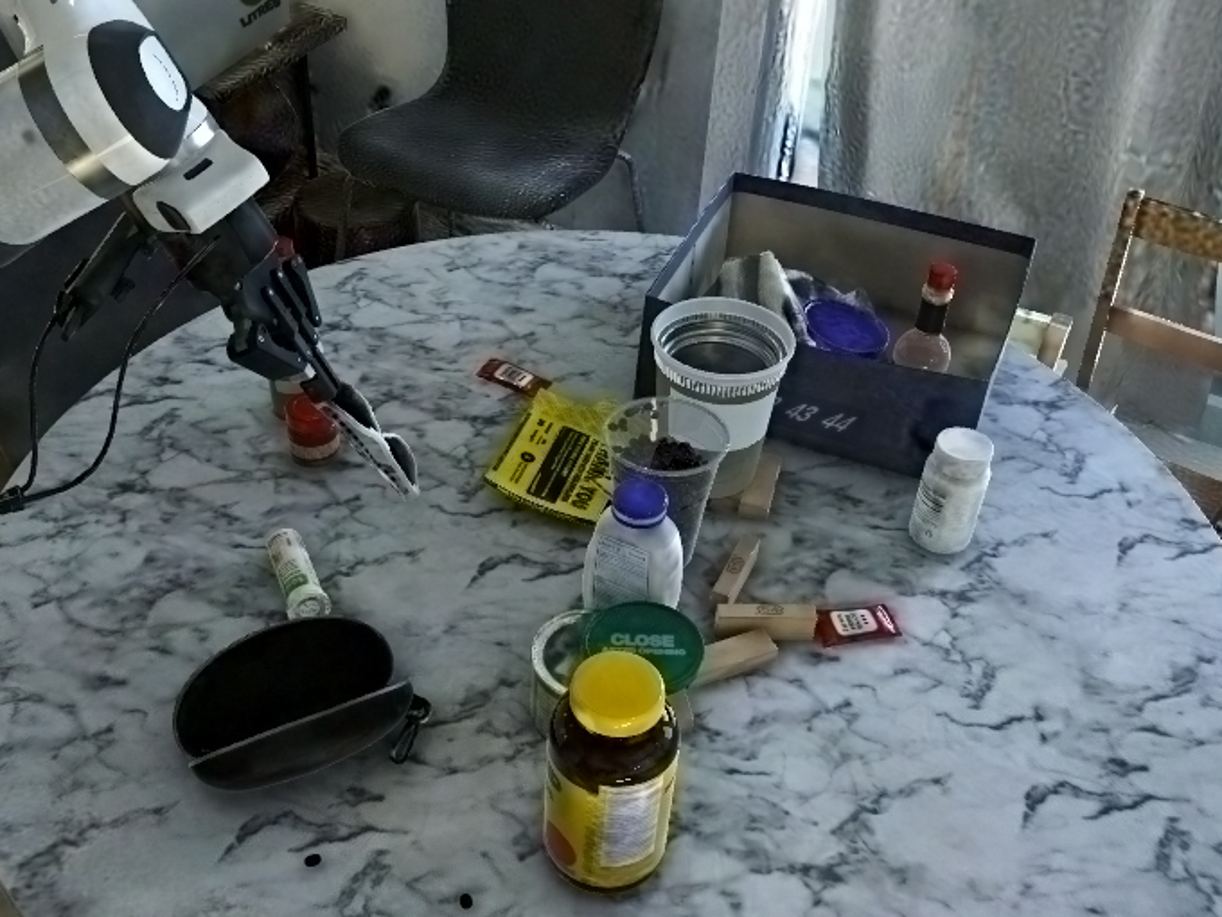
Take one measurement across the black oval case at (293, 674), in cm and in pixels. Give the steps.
Physical span ~ 11.1 cm
Opposite edges: (284, 620), (311, 772)
Span in the image = sqrt((311 - 284)**2 + (772 - 620)**2) = 154 px
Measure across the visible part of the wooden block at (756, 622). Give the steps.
Physical span ~ 7.6 cm
Opposite edges: (715, 622), (815, 622)
Span in the image = 815 - 715 = 100 px
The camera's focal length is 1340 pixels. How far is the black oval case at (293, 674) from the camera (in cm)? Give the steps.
Distance from the camera = focal length * physical span / span in the image = 1340 * 11.1 / 154 = 96.6 cm
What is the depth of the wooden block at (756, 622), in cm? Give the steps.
Distance from the camera = focal length * physical span / span in the image = 1340 * 7.6 / 100 = 101.8 cm
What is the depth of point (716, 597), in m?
1.042
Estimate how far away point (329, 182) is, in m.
2.824
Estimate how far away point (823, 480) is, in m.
1.185
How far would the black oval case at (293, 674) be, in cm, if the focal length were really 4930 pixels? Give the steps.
Distance from the camera = focal length * physical span / span in the image = 4930 * 11.1 / 154 = 355.3 cm
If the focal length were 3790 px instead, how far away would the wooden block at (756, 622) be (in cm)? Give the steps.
Distance from the camera = focal length * physical span / span in the image = 3790 * 7.6 / 100 = 288.0 cm
